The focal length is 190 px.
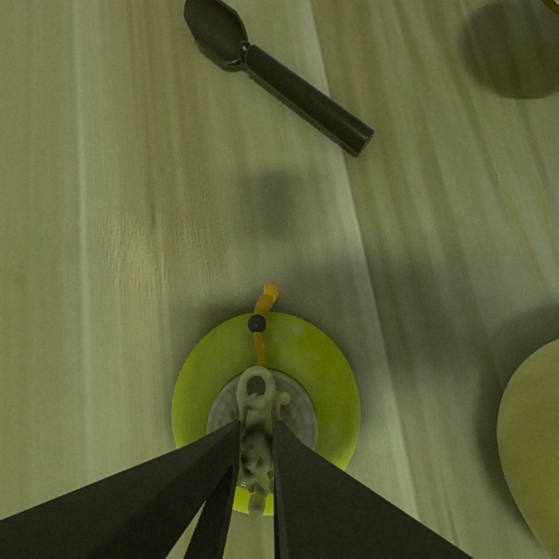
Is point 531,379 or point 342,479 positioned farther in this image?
point 531,379

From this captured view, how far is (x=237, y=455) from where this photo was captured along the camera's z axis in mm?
68

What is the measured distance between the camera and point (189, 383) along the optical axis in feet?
0.306

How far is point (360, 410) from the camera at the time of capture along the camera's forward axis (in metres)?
0.097

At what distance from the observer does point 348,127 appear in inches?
4.23

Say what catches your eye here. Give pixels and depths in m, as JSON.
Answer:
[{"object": "black tea scoop", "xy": [219, 41], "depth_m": 0.124}]

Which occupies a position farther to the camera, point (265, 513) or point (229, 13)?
point (229, 13)

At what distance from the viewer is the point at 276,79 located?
0.371ft

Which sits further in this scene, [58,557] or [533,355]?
[533,355]

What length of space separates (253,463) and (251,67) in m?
0.207

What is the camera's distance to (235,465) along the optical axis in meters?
0.066

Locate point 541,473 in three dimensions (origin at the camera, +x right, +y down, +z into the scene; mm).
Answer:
(100, 74, 71)

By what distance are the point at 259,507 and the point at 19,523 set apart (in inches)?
2.88

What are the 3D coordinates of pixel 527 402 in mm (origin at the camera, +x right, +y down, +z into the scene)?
(109, 54, 82)

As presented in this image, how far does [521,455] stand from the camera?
0.258 ft

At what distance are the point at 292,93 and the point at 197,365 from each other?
16.5 cm

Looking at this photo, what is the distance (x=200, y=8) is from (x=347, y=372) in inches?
9.36

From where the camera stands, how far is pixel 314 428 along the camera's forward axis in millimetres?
81
